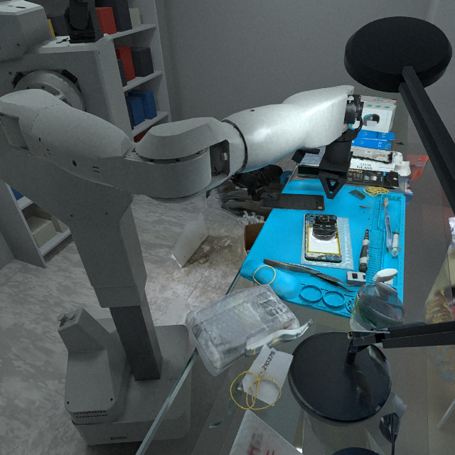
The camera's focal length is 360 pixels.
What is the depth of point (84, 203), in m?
1.05
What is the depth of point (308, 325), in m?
0.62
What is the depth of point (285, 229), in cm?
85.3
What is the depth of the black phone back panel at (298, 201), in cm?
94.5
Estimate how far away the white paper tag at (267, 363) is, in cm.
59.7
